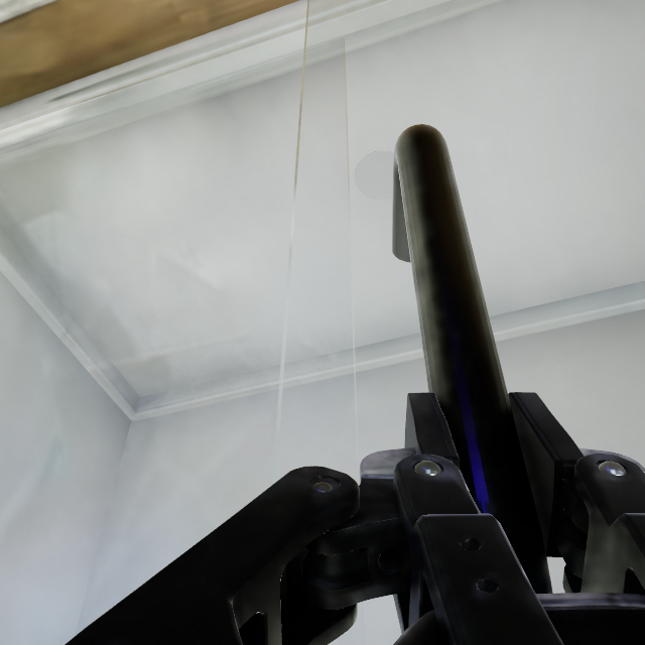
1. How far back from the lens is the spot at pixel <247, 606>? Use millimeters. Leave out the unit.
94
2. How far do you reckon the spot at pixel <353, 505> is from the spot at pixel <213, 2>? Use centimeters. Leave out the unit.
113.6
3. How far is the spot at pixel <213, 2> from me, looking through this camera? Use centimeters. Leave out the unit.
109.3
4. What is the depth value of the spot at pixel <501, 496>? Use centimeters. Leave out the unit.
13.7
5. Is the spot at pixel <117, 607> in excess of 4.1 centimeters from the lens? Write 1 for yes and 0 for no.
1
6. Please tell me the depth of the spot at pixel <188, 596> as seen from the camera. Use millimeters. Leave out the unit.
89
